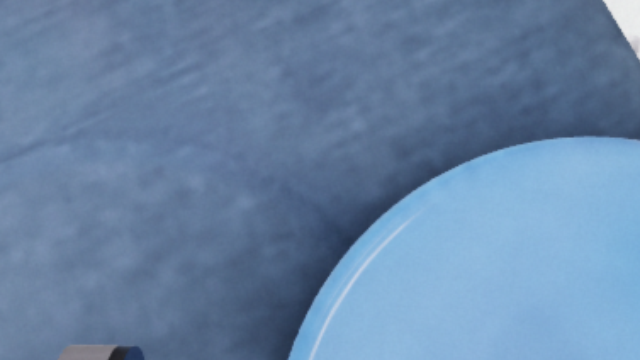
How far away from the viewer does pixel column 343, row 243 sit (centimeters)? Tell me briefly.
From the viewpoint of this photo, pixel column 343, row 243 is 16.2 centimeters away.
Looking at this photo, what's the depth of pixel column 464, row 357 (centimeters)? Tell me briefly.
Pixel column 464, row 357 sits 13.9 centimeters from the camera.
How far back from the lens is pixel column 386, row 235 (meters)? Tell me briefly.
From the viewpoint of this photo, pixel column 386, row 235 is 0.148 meters away.
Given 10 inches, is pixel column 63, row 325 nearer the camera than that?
yes
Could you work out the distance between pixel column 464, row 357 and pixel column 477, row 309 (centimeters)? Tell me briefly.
The distance of pixel column 464, row 357 from pixel column 477, row 309 is about 0.8 centimeters.
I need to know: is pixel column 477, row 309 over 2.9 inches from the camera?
yes
